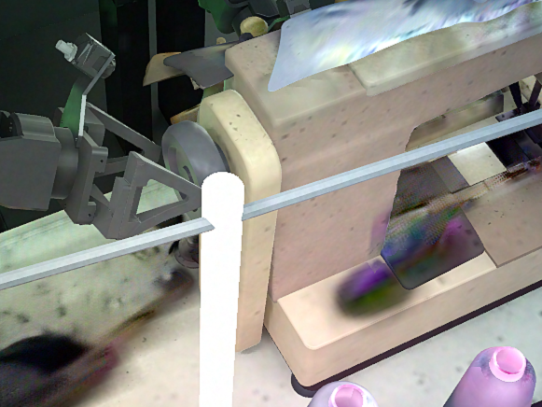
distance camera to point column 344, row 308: 45 in.
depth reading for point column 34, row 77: 83 in.
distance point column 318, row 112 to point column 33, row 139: 9 in.
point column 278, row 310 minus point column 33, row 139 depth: 10 in.
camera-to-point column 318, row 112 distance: 38 in.
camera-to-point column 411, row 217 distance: 47 in.
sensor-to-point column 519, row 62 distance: 42 in.
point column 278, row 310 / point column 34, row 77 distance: 43 in.
